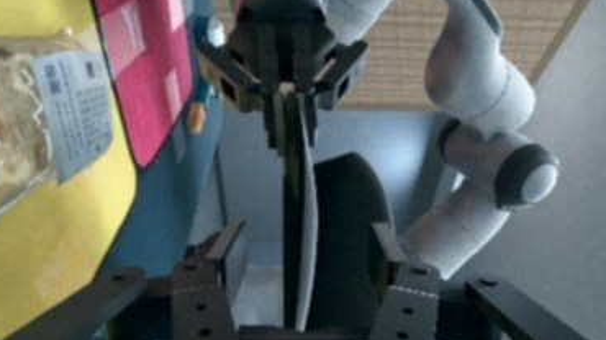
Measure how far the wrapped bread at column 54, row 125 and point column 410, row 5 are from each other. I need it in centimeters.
Approximately 92.8 centimeters.
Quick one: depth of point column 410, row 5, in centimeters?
About 92.5 centimeters.
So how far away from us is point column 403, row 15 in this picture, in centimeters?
About 94.6 centimeters from the camera.
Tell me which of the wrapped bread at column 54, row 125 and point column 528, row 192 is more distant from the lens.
point column 528, row 192
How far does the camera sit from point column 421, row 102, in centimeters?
Point column 421, row 102 sits about 118.7 centimeters away.
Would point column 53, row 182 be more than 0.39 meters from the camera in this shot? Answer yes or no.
No.
